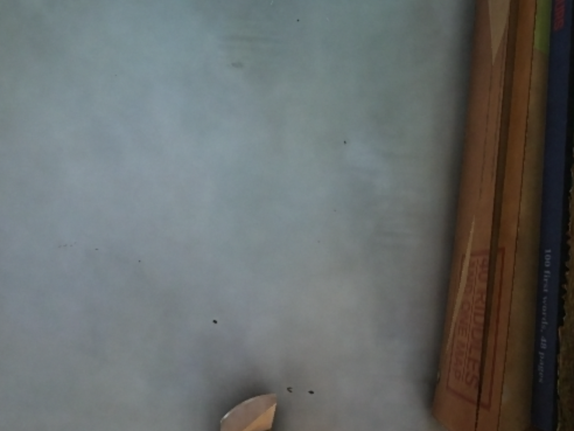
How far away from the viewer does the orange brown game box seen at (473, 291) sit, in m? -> Maybe 0.182 m.
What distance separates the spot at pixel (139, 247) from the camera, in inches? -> About 7.8 in from the camera.
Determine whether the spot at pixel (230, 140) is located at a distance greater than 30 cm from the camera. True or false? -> false
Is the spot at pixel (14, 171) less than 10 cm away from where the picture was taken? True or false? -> false
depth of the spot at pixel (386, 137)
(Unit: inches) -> It's 8.4 in away.
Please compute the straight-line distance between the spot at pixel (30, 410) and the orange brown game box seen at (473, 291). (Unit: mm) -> About 197 mm apart.
